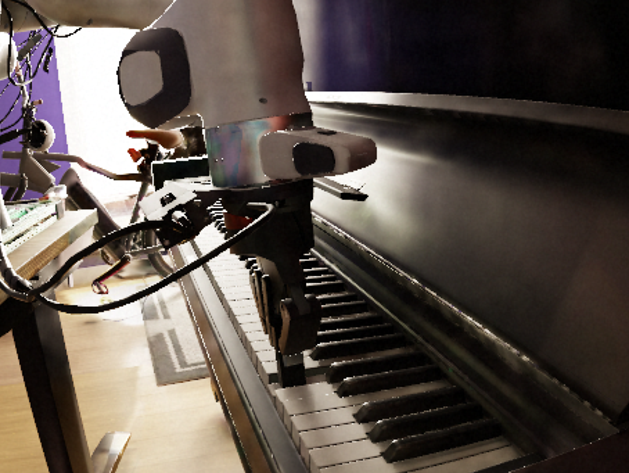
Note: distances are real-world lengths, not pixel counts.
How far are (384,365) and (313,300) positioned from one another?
12.1 cm

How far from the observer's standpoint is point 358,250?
0.671 meters

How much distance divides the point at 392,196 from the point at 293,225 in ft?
0.833

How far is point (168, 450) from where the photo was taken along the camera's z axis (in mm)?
1567

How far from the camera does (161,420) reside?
1719 mm

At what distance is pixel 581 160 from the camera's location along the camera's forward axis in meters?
0.436

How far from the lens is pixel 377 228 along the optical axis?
0.644m

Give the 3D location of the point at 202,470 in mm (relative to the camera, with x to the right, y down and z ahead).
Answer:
(-297, 647, 1474)

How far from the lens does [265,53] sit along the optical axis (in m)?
0.400

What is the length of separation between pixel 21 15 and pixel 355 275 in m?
0.549

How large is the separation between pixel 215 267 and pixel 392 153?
291 mm

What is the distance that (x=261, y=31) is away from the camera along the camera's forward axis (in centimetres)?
39.7

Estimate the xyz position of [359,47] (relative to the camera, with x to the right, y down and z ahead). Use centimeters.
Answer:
(8.2, -31.8, 94.1)

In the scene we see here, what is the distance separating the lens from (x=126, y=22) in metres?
0.593

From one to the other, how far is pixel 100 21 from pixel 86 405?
1.570m

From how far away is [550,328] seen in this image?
1.236 feet

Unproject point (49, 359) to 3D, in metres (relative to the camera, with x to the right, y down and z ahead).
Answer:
(-0.518, 0.240, 1.025)

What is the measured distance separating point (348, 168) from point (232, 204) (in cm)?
10.0
